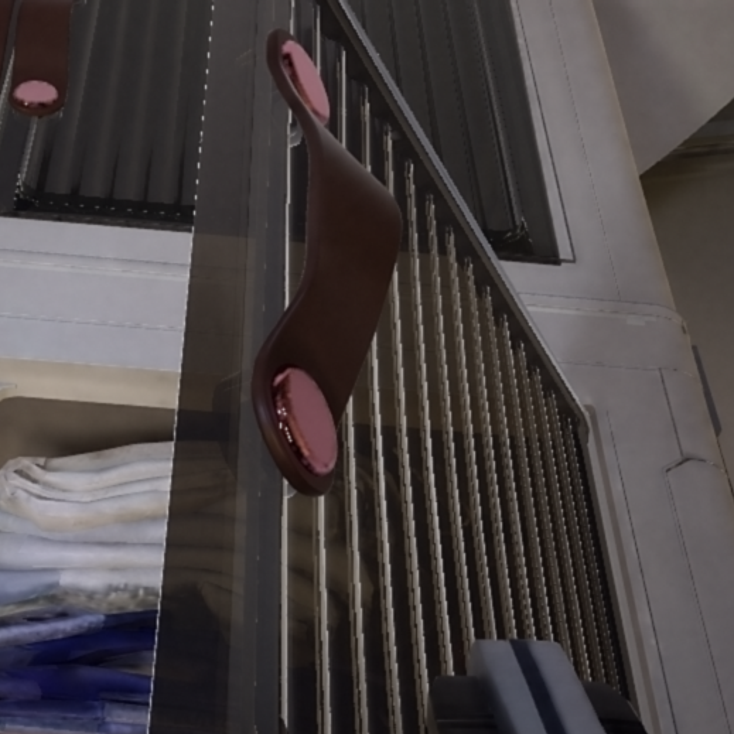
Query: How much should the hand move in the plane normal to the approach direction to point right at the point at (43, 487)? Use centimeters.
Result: Move the gripper 10.4 cm left and 3.3 cm down.
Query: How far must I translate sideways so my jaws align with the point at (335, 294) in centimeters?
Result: Looks like 2.3 cm left.
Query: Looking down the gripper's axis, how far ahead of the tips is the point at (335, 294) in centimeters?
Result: Approx. 1.1 cm.
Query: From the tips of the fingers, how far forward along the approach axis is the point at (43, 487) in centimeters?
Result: Close to 23.9 cm.
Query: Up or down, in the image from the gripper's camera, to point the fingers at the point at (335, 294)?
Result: Go up.
